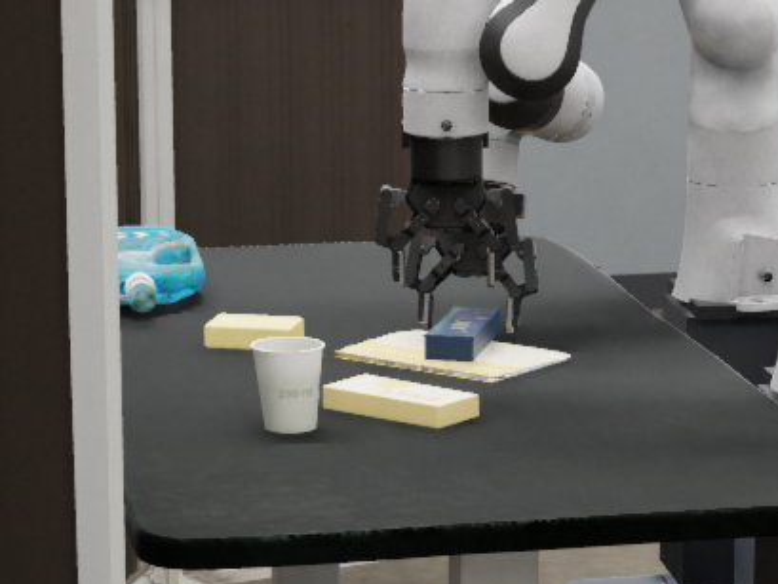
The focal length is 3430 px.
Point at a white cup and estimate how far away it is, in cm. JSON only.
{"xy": [291, 396], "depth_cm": 339.6}
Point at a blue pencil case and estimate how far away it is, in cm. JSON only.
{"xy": [474, 333], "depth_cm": 371.6}
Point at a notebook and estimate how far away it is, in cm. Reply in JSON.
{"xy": [396, 349], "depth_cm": 376.5}
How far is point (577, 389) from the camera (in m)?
3.62
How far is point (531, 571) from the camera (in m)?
3.29
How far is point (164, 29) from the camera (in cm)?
483.5
